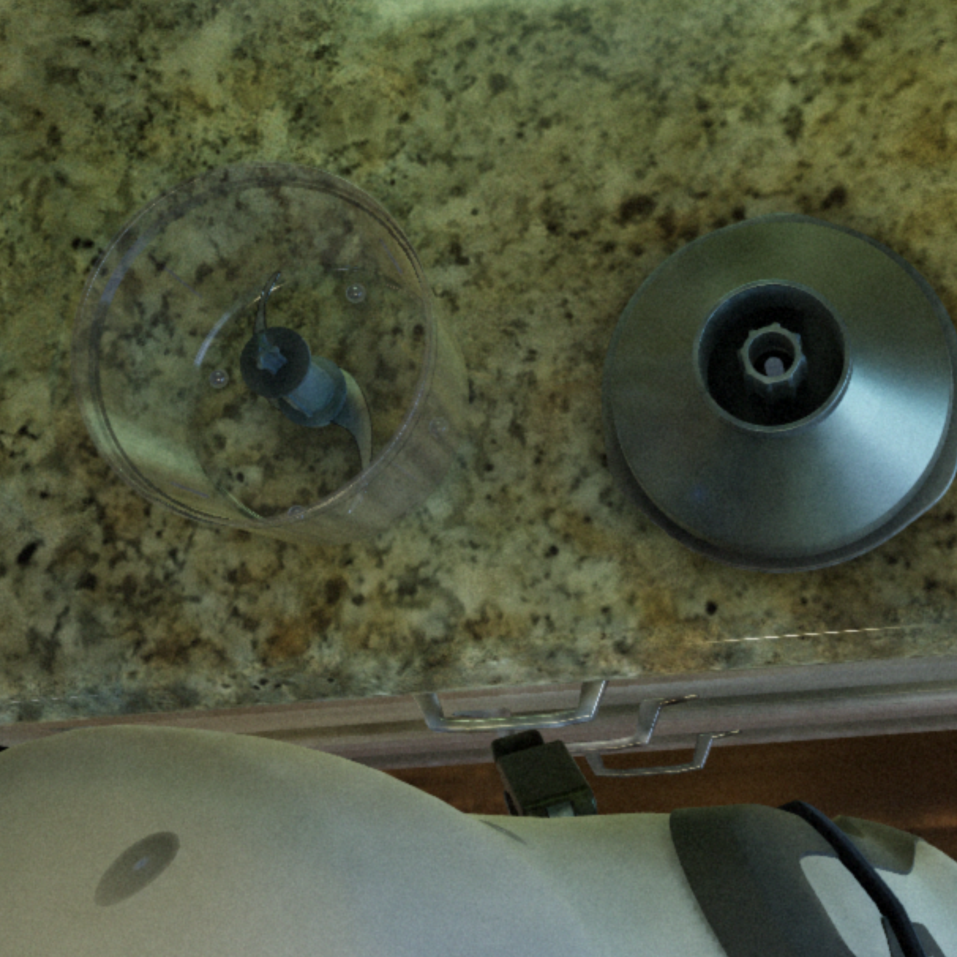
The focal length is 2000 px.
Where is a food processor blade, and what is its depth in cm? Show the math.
Position in the image: (343, 401)
Edges: (271, 404), (332, 361)
Apparent size = sqrt((332 - 271)^2 + (404 - 361)^2) = 75 px
Actual size ≈ 3.1 cm
Distance from the camera = focal length * actual size / apparent size = 2000 * 3.1 / 75 = 82.7 cm
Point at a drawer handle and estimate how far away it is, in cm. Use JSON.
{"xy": [431, 708], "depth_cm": 89.2}
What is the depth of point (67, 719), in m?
0.830
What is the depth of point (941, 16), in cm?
80.0
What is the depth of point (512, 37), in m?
0.834
